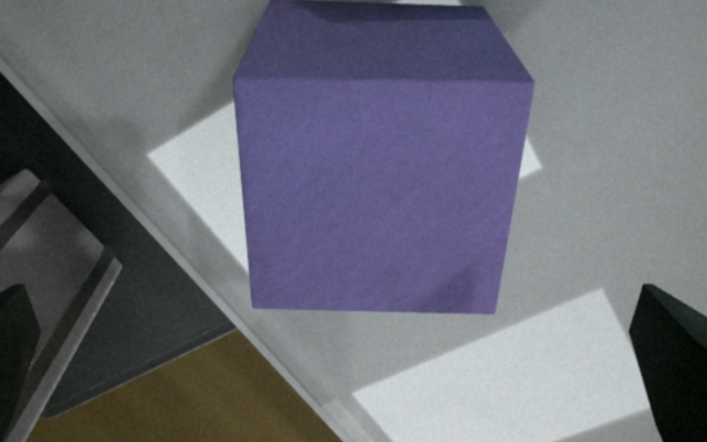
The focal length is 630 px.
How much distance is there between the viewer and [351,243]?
5.59 inches

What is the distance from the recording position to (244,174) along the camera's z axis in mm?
133

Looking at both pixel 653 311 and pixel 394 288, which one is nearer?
pixel 653 311

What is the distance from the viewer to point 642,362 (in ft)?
0.325

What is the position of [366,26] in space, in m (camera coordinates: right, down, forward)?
(0.003, -0.047, 0.152)

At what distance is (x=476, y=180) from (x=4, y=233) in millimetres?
663

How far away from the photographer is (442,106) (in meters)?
0.125

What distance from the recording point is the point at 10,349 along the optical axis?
0.095 metres

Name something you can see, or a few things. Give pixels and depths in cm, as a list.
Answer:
- purple block (371,98): 12.4 cm

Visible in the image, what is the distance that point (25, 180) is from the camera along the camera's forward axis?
73.8 cm

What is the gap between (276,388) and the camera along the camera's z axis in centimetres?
130.2

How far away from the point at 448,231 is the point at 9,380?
0.088 meters

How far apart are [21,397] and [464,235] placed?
1.932 ft

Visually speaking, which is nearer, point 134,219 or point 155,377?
point 134,219

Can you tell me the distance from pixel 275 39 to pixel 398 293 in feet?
0.213

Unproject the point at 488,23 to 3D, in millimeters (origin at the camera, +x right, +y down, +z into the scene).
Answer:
(34, -49, 156)

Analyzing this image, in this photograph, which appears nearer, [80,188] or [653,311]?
[653,311]

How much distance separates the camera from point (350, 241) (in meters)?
0.142
